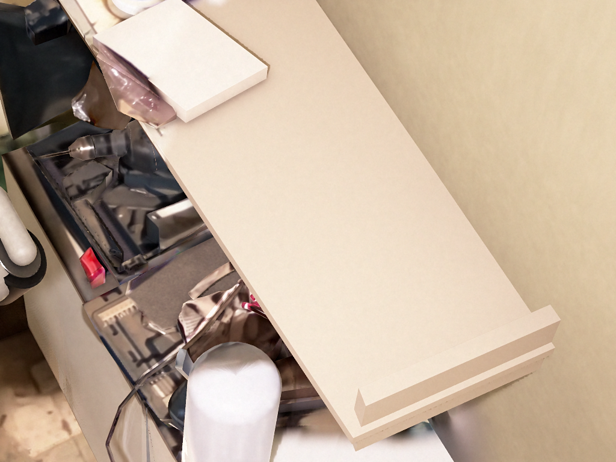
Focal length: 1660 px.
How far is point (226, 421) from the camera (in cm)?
213.8
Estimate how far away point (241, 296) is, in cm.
243.4
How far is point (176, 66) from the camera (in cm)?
215.5
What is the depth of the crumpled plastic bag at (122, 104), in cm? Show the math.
Actual span ≈ 8.0 cm
Edges: (105, 128), (140, 81)
Span in the image = √((140 - 105)² + (128 - 81)²) = 59 px
Depth = focal length · actual span / span in the image = 1660 · 8.0 / 59 = 225.1 cm
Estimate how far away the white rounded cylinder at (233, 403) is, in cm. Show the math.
Actual span ≈ 12.3 cm
Edges: (186, 399), (279, 407)
Span in the image = √((279 - 186)² + (407 - 399)²) = 93 px
Depth = focal length · actual span / span in the image = 1660 · 12.3 / 93 = 219.5 cm
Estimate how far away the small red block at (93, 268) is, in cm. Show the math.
Actual span ≈ 5.6 cm
Edges: (86, 250), (100, 285)
Span in the image = √((100 - 86)² + (285 - 250)²) = 38 px
Depth = focal length · actual span / span in the image = 1660 · 5.6 / 38 = 244.6 cm
